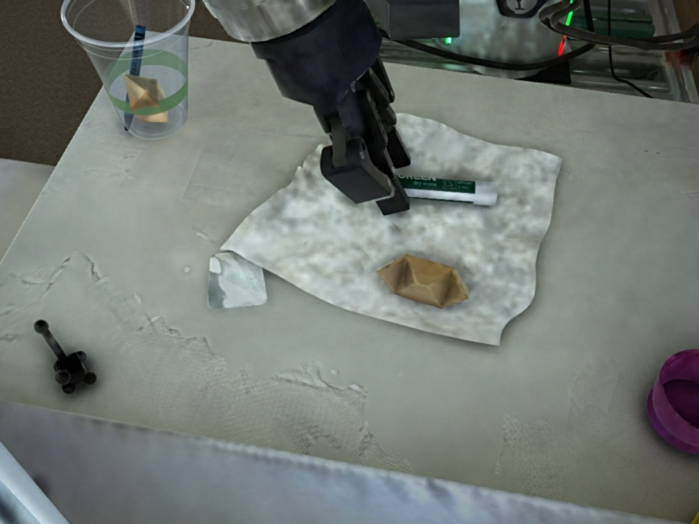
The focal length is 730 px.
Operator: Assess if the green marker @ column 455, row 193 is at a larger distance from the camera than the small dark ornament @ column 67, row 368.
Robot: Yes.
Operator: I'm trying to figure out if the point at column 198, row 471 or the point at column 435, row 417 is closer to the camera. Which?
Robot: The point at column 198, row 471.
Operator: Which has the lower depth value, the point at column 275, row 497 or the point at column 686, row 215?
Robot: The point at column 275, row 497.
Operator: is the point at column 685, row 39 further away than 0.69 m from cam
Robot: Yes.
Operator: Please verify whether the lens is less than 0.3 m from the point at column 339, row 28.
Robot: No.
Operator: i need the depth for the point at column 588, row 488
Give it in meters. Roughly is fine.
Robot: ~0.43 m.
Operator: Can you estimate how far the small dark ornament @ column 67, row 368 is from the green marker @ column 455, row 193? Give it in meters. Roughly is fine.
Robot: ~0.30 m.
